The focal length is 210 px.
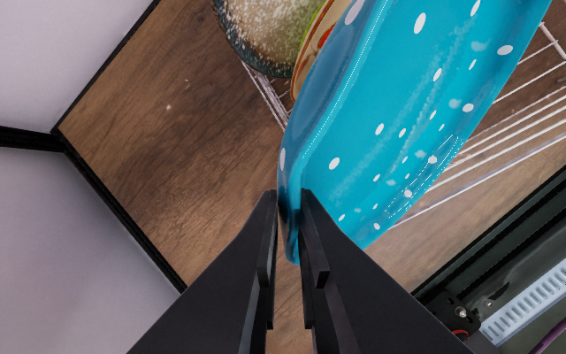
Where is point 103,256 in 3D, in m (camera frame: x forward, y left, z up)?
(0.395, 0.342, -0.151)

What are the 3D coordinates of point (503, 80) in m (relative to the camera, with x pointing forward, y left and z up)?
(0.149, -0.159, 0.069)

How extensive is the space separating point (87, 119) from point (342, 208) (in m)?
0.556

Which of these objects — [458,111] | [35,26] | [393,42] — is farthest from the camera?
[35,26]

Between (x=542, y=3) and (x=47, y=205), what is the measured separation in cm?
65.9

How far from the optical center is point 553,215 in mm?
304

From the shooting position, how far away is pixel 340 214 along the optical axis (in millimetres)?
147

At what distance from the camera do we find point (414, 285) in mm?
334

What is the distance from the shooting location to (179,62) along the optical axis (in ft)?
1.320

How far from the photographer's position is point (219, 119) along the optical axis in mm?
389

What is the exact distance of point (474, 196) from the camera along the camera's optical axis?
32.0cm

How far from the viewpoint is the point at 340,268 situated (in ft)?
0.152

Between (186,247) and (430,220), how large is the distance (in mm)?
432

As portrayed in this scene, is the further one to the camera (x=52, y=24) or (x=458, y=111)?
(x=52, y=24)

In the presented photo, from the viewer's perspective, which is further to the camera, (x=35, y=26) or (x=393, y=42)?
(x=35, y=26)

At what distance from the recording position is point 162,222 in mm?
406
